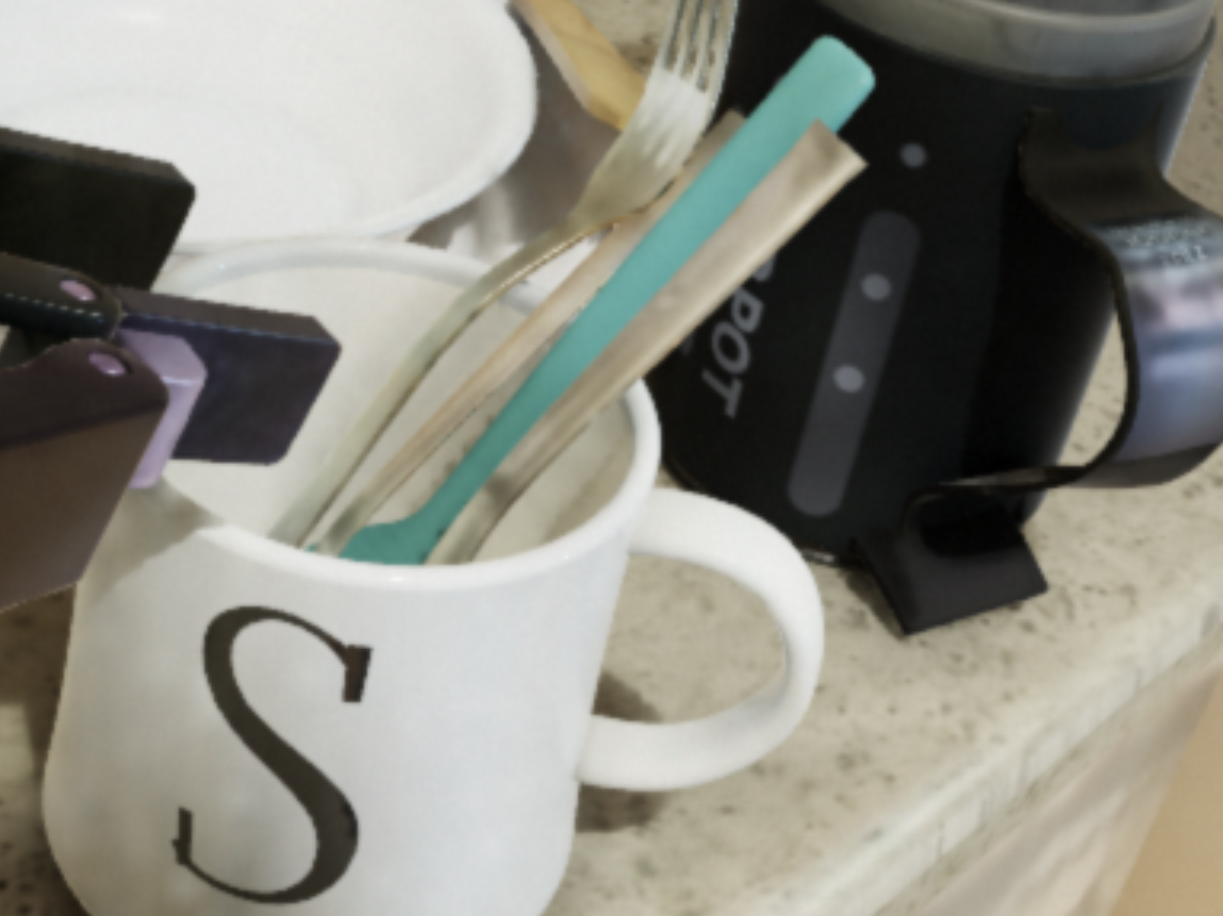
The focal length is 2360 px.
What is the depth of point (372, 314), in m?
0.429
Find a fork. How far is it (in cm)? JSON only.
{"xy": [649, 333], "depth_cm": 38.9}
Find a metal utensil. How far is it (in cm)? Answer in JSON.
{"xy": [630, 186], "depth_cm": 42.0}
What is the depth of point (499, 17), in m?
0.603
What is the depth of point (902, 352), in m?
0.500
